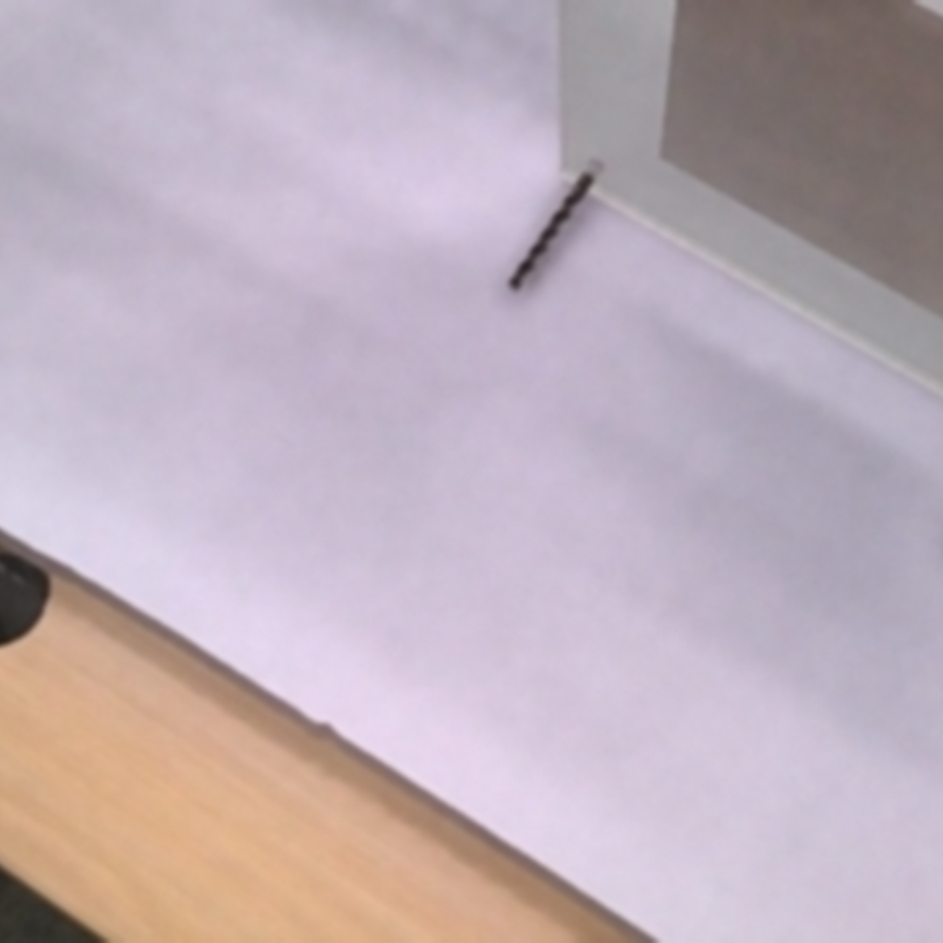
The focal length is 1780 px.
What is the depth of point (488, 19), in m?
0.816
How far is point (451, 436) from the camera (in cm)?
71.9
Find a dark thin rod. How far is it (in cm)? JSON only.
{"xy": [533, 263], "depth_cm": 74.8}
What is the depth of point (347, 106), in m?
0.792
